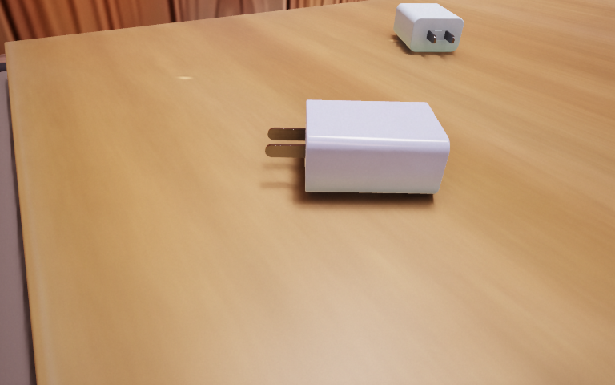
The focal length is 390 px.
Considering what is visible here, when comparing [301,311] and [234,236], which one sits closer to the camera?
[301,311]

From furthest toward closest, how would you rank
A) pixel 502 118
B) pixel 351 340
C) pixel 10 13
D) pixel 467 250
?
pixel 10 13, pixel 502 118, pixel 467 250, pixel 351 340

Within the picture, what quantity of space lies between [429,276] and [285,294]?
0.042 meters

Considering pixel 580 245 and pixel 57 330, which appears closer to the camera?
pixel 57 330

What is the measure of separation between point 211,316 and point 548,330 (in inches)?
3.38

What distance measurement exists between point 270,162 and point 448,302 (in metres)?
0.087

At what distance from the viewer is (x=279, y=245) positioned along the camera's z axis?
12.1cm

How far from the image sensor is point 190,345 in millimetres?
93

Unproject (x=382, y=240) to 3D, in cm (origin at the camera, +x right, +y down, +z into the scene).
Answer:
(2.4, 1.5, 12.4)

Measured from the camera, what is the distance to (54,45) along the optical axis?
0.275 metres

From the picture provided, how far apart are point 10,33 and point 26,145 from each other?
0.724ft

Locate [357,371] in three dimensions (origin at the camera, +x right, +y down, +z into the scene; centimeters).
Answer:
(1.1, 4.1, 8.9)

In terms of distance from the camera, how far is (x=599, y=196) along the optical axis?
146 millimetres

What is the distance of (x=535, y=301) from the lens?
0.349 ft

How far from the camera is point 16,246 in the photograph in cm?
15.5

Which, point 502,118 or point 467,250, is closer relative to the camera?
point 467,250

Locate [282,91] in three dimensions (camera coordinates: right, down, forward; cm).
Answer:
(-1.4, -5.7, 21.9)

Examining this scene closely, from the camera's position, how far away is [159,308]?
0.333ft

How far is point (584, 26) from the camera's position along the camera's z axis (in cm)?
35.8

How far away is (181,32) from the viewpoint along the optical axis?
0.309 metres

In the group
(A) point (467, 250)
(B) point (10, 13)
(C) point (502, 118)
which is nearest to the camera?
(A) point (467, 250)
